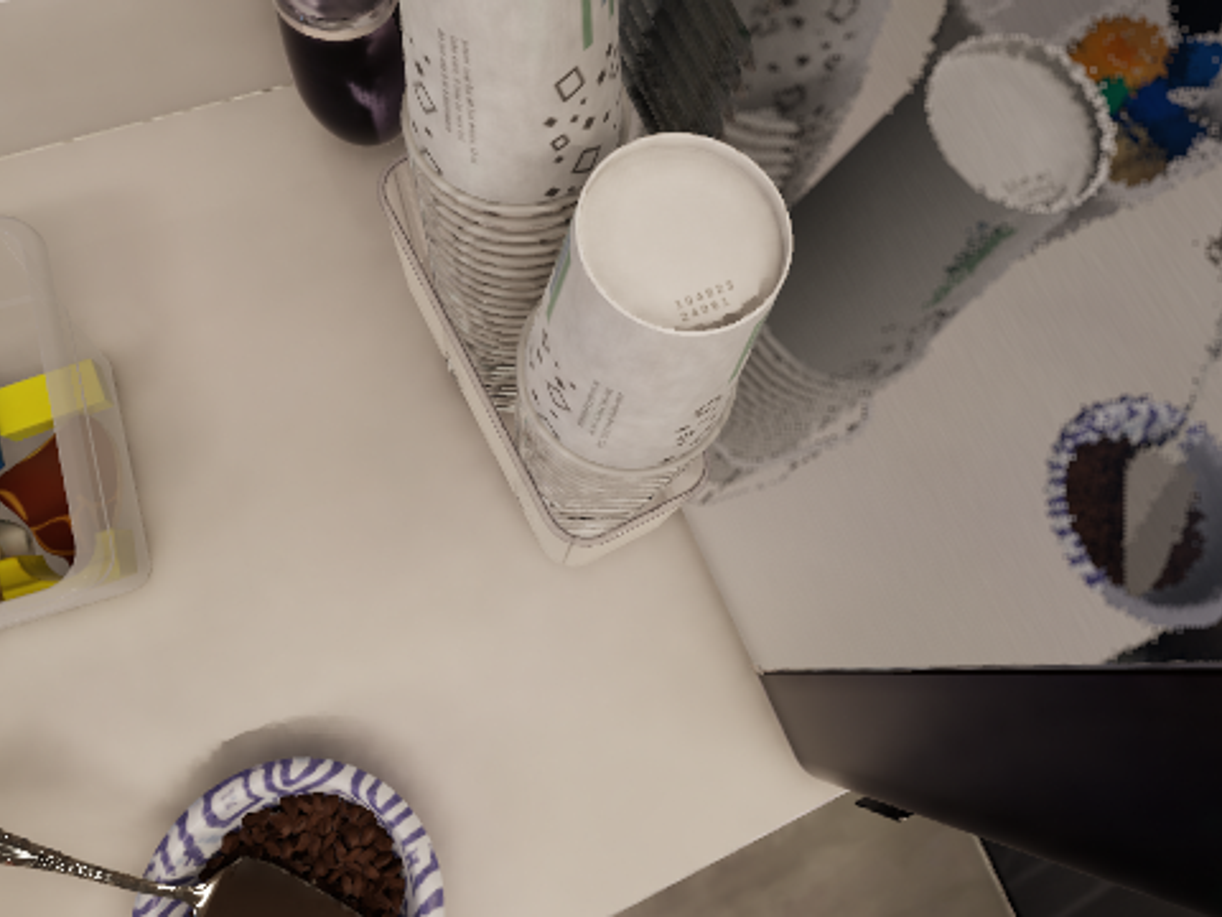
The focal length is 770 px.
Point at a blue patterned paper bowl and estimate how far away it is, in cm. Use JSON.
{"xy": [194, 846], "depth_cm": 39.6}
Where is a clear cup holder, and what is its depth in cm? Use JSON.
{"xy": [403, 207], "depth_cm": 46.4}
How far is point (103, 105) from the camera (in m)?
0.51
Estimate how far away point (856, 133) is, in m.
0.21
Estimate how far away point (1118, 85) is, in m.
0.14
